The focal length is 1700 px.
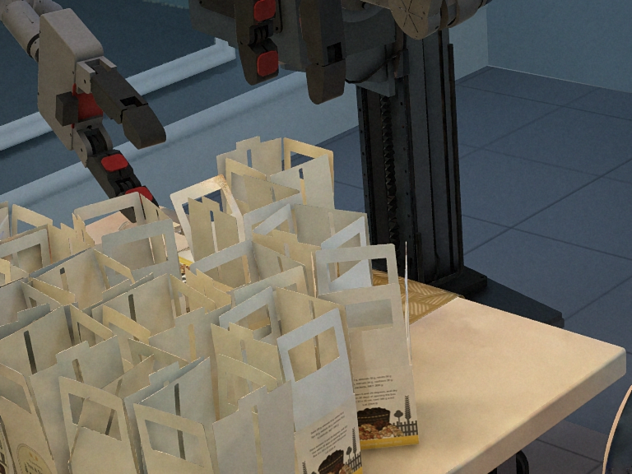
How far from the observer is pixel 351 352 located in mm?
1862

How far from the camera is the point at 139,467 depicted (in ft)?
5.506

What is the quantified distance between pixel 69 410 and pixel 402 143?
48.45 inches

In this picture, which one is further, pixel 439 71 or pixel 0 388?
pixel 439 71

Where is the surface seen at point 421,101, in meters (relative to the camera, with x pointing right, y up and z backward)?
(0.175, 0.223, -2.809)

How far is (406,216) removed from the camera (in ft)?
9.461

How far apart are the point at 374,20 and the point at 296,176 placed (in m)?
0.498

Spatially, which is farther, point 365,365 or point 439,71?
point 439,71

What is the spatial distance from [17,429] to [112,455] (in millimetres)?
152

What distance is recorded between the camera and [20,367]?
181.2 centimetres

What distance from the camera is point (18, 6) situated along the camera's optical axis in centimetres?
251.3

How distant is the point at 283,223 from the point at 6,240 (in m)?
0.348

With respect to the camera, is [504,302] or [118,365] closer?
[118,365]

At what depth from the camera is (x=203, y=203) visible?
81.84 inches

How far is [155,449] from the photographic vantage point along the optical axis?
168.0cm

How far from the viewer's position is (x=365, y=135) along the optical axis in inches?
115.07

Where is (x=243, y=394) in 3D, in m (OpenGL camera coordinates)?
(-0.077, -0.166, -1.788)

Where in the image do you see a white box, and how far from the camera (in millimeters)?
[392, 406], 1897 millimeters
